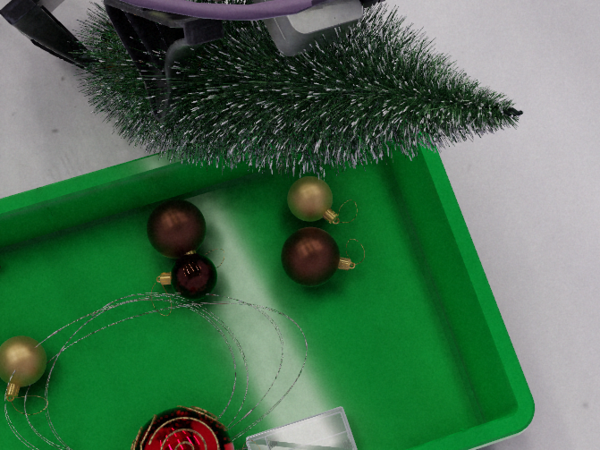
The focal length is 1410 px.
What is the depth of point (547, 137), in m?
1.018
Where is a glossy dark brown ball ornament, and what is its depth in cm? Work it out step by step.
Location: (188, 275)
Edge pixels: (176, 292), (209, 259)
Size in pixels = √((209 - 176)² + (292 - 259)²) = 47 px
Physical size ≈ 3.1 cm
Distance from the camera = focal length · physical size / size in pixels = 1410 · 3.1 / 47 = 93.0 cm
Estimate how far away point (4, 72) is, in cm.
101.7
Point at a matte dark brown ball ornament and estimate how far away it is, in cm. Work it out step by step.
Location: (180, 218)
Edge pixels: (147, 236), (204, 219)
Size in pixels = √((204 - 147)² + (236 - 219)²) = 59 px
Physical size ≈ 3.9 cm
Distance from the camera = focal length · physical size / size in pixels = 1410 · 3.9 / 59 = 93.2 cm
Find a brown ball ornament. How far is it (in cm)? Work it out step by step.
Location: (313, 257)
Edge pixels: (290, 234), (329, 279)
Size in pixels = √((329 - 290)² + (279 - 234)²) = 60 px
Physical size ≈ 3.9 cm
Distance from the camera = focal length · physical size / size in pixels = 1410 · 3.9 / 60 = 91.7 cm
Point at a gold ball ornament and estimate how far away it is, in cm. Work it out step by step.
Location: (300, 197)
Edge pixels: (287, 196), (332, 201)
Size in pixels = √((332 - 287)² + (201 - 196)²) = 45 px
Physical size ≈ 3.1 cm
Distance from the camera = focal length · physical size / size in pixels = 1410 · 3.1 / 45 = 97.1 cm
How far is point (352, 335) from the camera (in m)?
0.949
